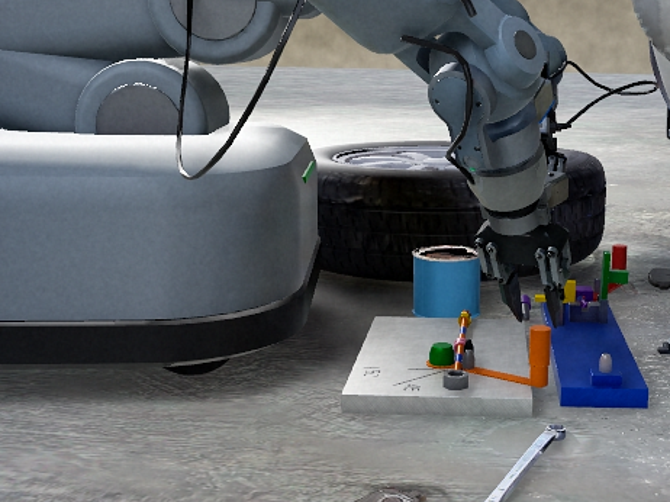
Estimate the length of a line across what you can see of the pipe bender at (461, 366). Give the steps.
Actual size ≈ 22.7 cm
Edges: (353, 364), (548, 369)
Size in pixels = √((548 - 353)² + (369 - 364)²) = 195 px
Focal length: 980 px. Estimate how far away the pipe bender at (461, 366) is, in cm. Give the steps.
Depth = focal length × actual size / size in pixels = 980 × 22.7 / 195 = 114.1 cm
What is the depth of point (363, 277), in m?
1.615
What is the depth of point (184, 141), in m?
1.105
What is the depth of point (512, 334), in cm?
124.8
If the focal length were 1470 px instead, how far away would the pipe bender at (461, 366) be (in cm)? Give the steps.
Depth = focal length × actual size / size in pixels = 1470 × 22.7 / 195 = 171.1 cm
